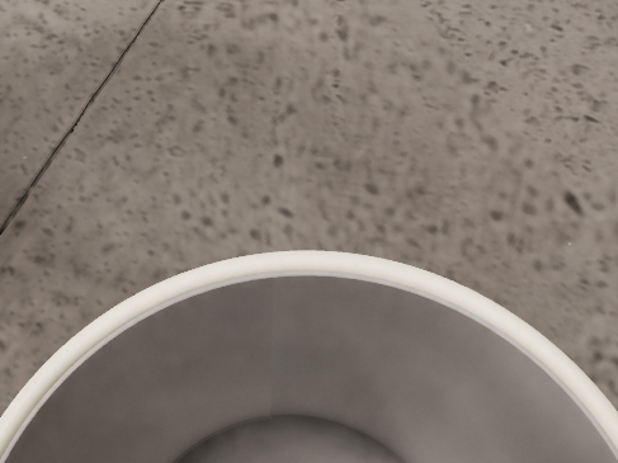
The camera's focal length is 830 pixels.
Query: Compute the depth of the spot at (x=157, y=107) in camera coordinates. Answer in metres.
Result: 0.221 metres
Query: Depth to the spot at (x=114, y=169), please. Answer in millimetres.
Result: 214 millimetres
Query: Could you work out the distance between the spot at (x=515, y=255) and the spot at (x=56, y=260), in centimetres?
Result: 11.4 centimetres
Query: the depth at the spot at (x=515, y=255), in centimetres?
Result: 21.0 centimetres
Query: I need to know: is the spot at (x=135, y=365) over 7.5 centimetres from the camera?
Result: yes
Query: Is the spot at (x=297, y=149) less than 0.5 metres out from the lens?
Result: yes
